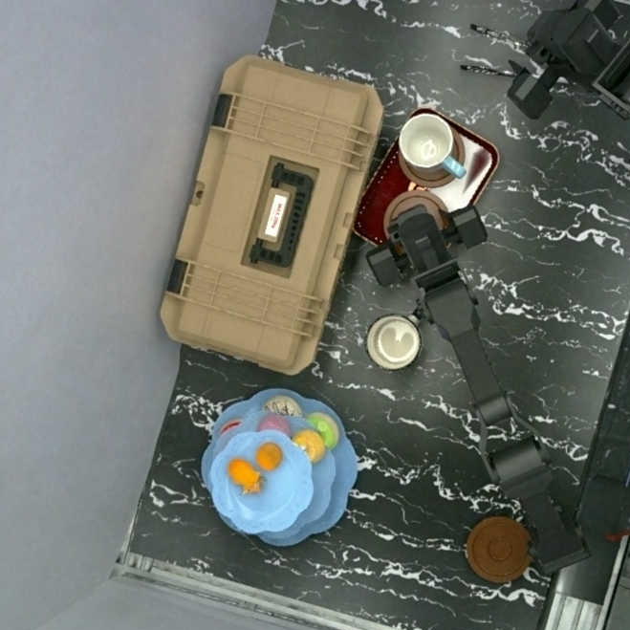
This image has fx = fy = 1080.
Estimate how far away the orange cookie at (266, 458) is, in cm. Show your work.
True size ≈ 4.3 cm
Edges: (259, 466), (278, 446)
Size in pixels = √((278 − 259)² + (466 − 446)²) = 28 px
Distance = focal length × true size ÷ size in pixels = 1080 × 4.3 ÷ 28 = 165.9 cm
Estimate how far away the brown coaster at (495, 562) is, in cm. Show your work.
True size ≈ 11.1 cm
Edges: (499, 515), (499, 582)
Size in pixels = 582 − 515 = 67 px
Distance = focal length × true size ÷ size in pixels = 1080 × 11.1 ÷ 67 = 178.9 cm
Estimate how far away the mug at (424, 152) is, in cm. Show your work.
True size ≈ 7.6 cm
Edges: (406, 159), (453, 142)
Size in pixels = √((453 − 406)² + (159 − 142)²) = 50 px
Distance = focal length × true size ÷ size in pixels = 1080 × 7.6 ÷ 50 = 164.2 cm
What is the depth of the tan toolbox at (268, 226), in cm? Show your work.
True size ≈ 43.3 cm
Edges: (233, 356), (310, 72)
Size in pixels = √((310 − 233)² + (356 − 72)²) = 294 px
Distance = focal length × true size ÷ size in pixels = 1080 × 43.3 ÷ 294 = 159.1 cm
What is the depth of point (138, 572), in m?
1.949
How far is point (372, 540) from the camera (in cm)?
182.3
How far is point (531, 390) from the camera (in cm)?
178.3
